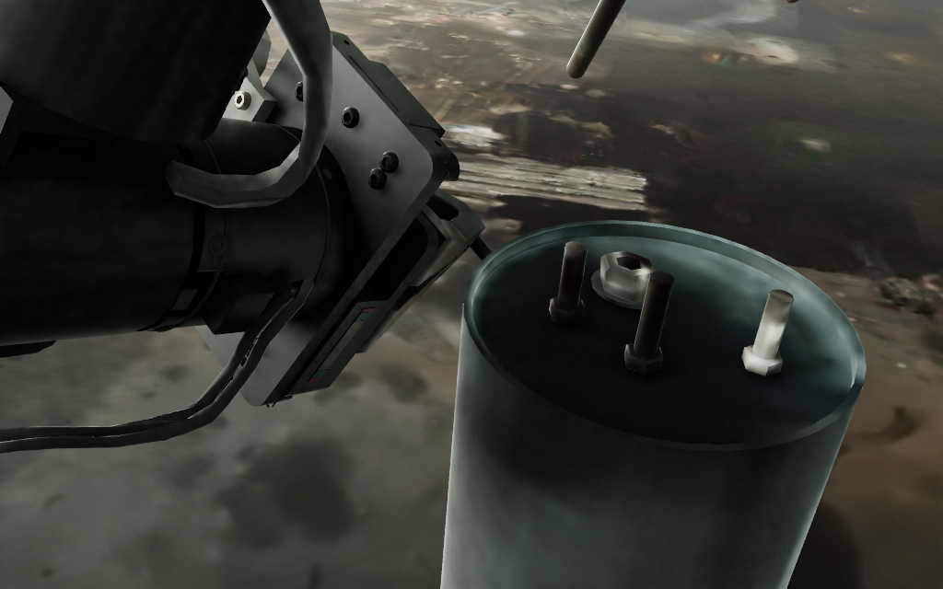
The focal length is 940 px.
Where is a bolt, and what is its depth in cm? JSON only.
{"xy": [573, 254], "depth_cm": 21.9}
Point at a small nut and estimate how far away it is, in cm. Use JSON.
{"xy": [622, 269], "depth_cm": 23.6}
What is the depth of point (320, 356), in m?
0.287
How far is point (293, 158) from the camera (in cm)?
20.9
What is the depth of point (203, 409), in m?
0.229
